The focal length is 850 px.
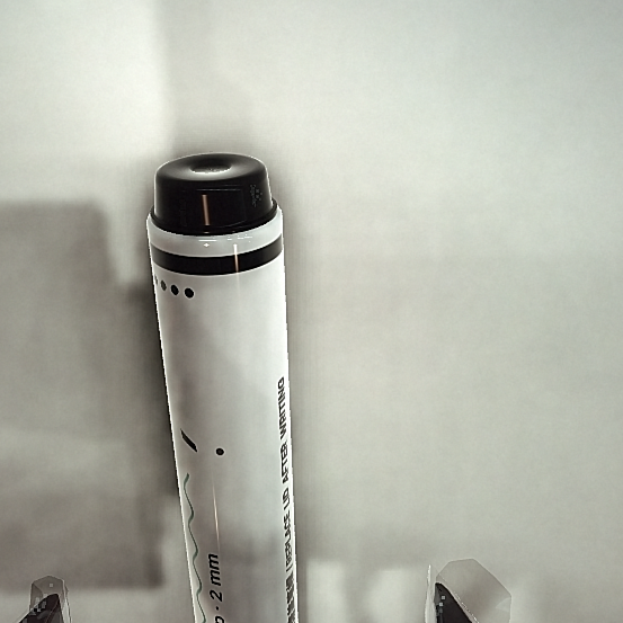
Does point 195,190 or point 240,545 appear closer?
point 195,190

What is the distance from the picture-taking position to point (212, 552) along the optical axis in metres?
0.111

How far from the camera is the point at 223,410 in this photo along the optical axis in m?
0.101

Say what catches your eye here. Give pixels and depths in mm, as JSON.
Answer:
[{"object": "marker", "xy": [249, 453], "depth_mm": 104}]

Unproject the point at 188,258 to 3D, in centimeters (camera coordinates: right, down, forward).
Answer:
(-1.3, -0.6, 9.2)

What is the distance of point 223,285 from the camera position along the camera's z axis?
0.306 ft

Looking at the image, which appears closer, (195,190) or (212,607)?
(195,190)

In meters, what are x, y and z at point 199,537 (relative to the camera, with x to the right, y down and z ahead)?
(-0.015, 0.030, 0.111)

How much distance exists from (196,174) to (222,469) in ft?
0.119

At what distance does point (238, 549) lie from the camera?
11.0cm

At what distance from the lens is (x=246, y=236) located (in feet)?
0.301

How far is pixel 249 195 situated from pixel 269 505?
0.135ft

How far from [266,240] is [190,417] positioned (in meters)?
0.024

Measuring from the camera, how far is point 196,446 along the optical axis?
0.104 m

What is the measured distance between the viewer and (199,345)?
0.097 m

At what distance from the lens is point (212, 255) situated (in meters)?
0.092

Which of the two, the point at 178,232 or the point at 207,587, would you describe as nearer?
the point at 178,232

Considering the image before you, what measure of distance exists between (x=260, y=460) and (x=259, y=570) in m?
0.018
